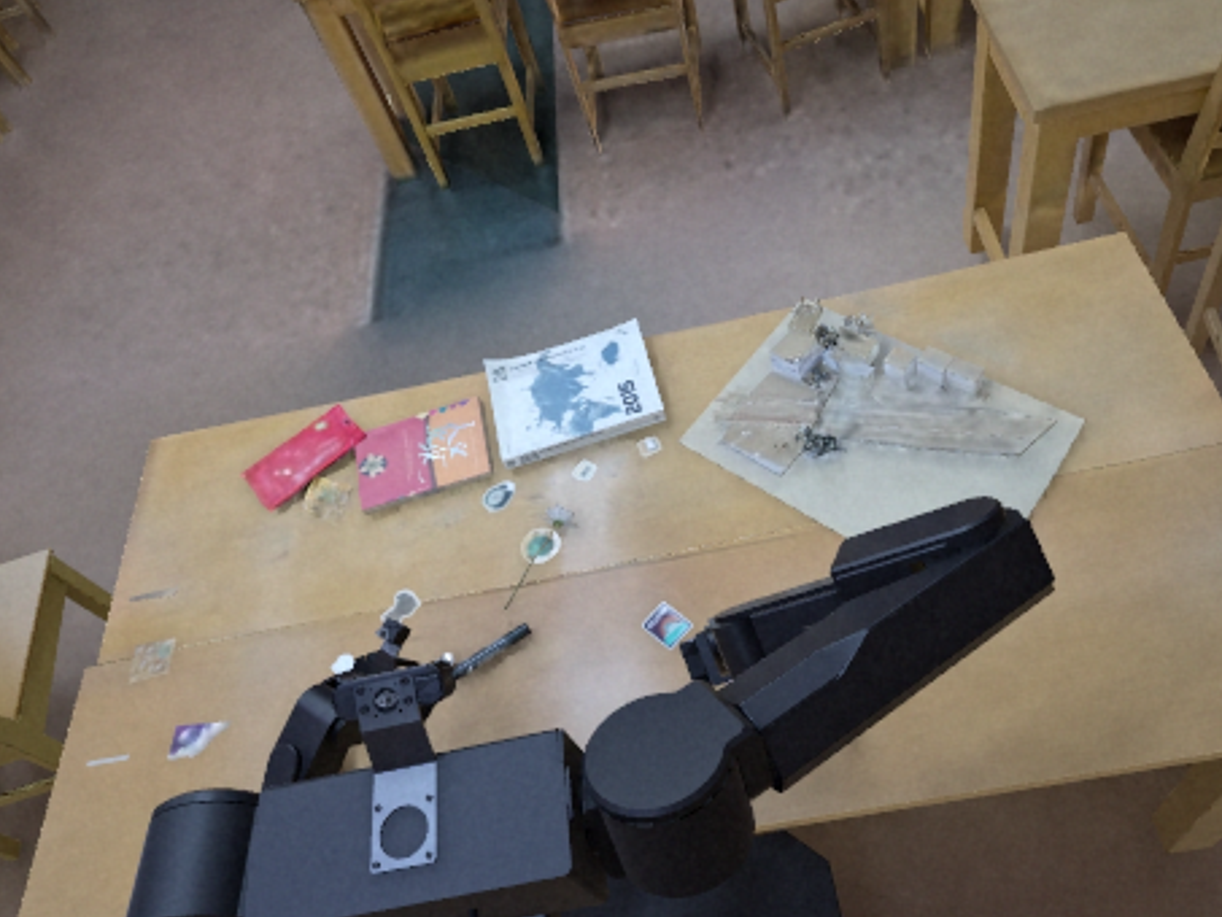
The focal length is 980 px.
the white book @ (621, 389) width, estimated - 0.28 meters
